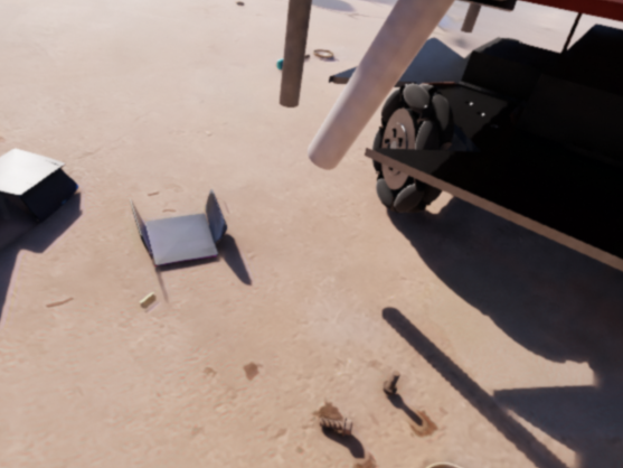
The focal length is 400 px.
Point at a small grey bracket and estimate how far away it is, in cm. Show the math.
Location: (199, 242)
Edges: (138, 233), (224, 220)
Apparent span = sqrt((224 - 138)^2 + (233 - 220)^2) = 87 px
Real span: about 8.2 cm
Depth = focal length * real span / apparent span = 400 * 8.2 / 87 = 37.7 cm
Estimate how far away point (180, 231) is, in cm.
42.4
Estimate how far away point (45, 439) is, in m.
0.262
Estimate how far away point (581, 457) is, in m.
0.291
